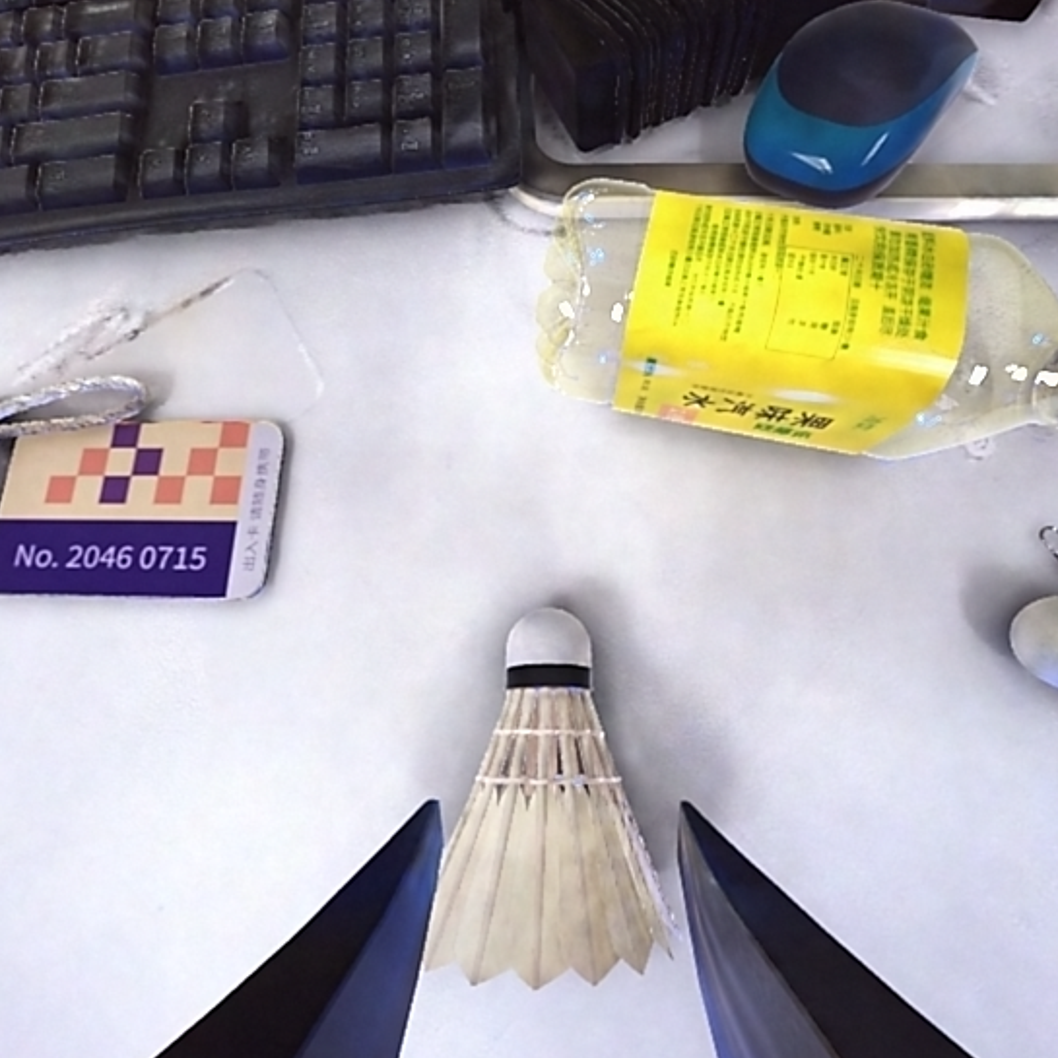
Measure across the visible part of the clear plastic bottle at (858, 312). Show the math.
Real size ≈ 6.4 cm
Opposite edges: (839, 452), (872, 217)
Size in the image = √((872 − 839)² + (452 − 217)²) = 237 px
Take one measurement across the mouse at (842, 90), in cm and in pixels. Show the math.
Real size ≈ 5.4 cm
Opposite edges: (784, 47), (919, 147)
Size in the image = √((919 − 784)² + (147 − 47)²) = 168 px
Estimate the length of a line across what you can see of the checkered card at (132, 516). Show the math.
Real size ≈ 6.7 cm
Opposite edges: (131, 599), (135, 421)
Size in the image = √((135 − 131)² + (599 − 421)²) = 178 px
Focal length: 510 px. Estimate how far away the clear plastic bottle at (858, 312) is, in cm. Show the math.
Distance from the camera = focal length × real size / size in the image = 510 × 6.4 / 237 = 13.8 cm
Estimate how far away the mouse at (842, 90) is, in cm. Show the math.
Distance from the camera = focal length × real size / size in the image = 510 × 5.4 / 168 = 16.4 cm
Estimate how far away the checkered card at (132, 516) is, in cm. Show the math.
Distance from the camera = focal length × real size / size in the image = 510 × 6.7 / 178 = 19.2 cm
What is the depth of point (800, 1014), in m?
0.051
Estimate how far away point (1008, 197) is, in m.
0.179
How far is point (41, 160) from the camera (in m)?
0.204
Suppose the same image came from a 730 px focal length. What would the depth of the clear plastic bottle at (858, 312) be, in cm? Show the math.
Distance from the camera = focal length × real size / size in the image = 730 × 6.4 / 237 = 19.7 cm
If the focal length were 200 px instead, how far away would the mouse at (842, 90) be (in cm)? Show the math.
Distance from the camera = focal length × real size / size in the image = 200 × 5.4 / 168 = 6.4 cm
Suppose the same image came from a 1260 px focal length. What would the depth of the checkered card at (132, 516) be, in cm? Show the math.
Distance from the camera = focal length × real size / size in the image = 1260 × 6.7 / 178 = 47.4 cm
